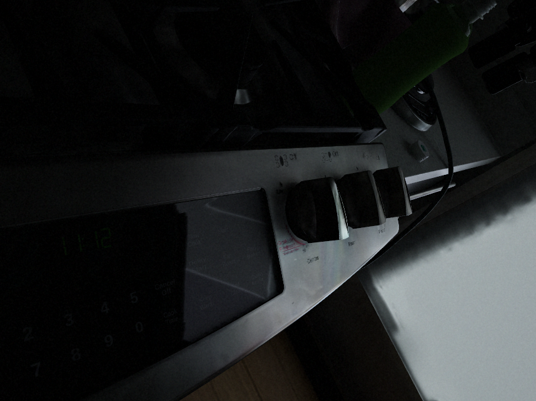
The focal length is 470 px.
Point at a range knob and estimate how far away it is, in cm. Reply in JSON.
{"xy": [322, 217], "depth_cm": 37.9}
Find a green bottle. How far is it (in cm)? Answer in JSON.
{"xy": [442, 30], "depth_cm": 51.9}
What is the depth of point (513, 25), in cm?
40.3
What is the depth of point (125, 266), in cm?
26.0
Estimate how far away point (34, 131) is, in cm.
30.1
